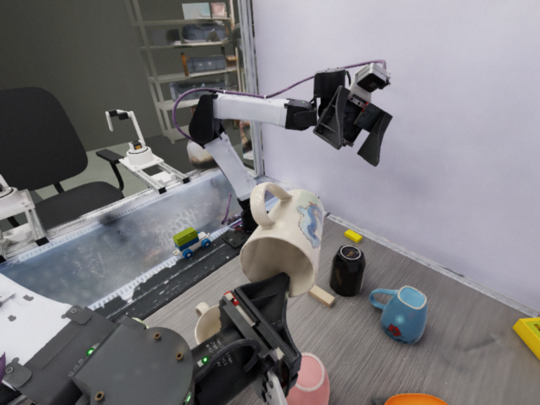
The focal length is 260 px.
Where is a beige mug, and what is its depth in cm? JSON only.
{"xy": [271, 247], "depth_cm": 38.0}
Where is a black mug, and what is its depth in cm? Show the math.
Position in the image: (344, 258)
Opposite edges: (343, 296), (351, 245)
Span in pixels = √((351 − 343)² + (296 − 245)²) = 52 px
Real span ≈ 13.0 cm
Depth = focal length × real span / span in pixels = 260 × 13.0 / 52 = 65.0 cm
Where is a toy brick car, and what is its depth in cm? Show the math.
Position in the image: (188, 253)
Opposite edges: (177, 255), (209, 235)
Span in pixels = √((209 − 177)² + (255 − 235)²) = 38 px
Real span ≈ 11.4 cm
Depth = focal length × real span / span in pixels = 260 × 11.4 / 38 = 78.0 cm
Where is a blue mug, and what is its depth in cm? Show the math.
Position in the image: (402, 304)
Opposite edges: (397, 289), (403, 343)
Span in pixels = √((403 − 397)² + (343 − 289)²) = 54 px
Real span ≈ 11.5 cm
Depth = focal length × real span / span in pixels = 260 × 11.5 / 54 = 55.4 cm
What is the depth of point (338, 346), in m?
0.55
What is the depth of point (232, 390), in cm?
22.5
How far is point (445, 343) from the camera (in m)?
0.54
